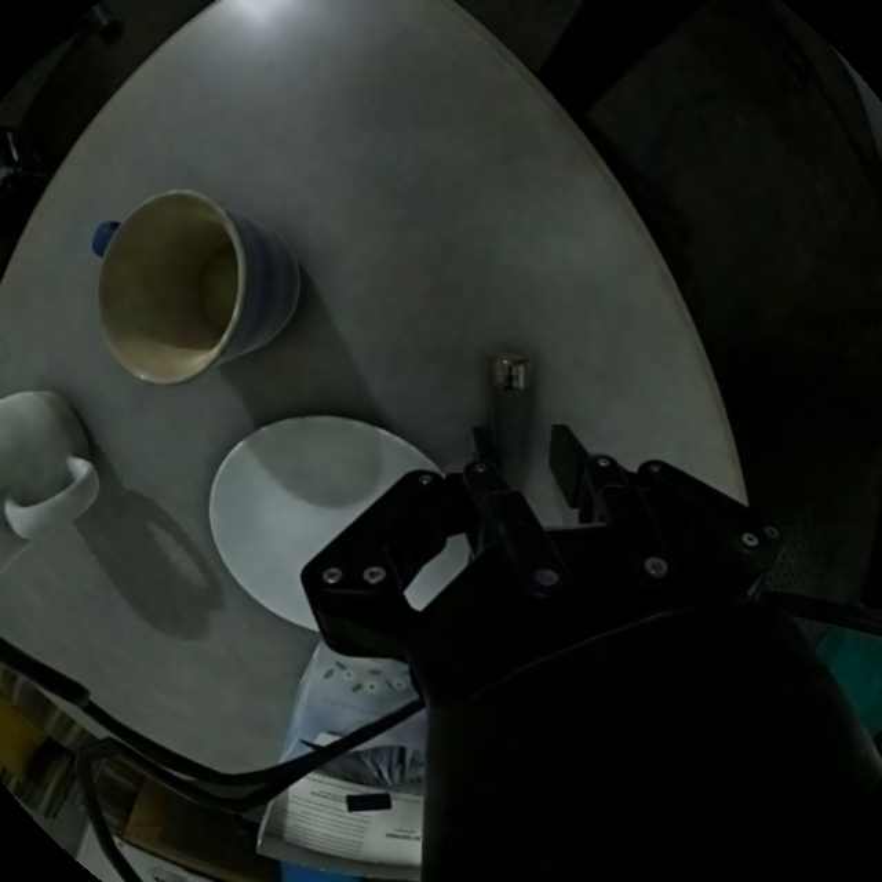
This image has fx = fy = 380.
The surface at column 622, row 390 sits 0.06m from the gripper's fingertips.
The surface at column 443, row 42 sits 0.20m from the gripper's fingertips.
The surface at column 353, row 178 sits 0.14m from the gripper's fingertips.
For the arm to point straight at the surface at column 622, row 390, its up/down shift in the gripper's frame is 0.02m up.
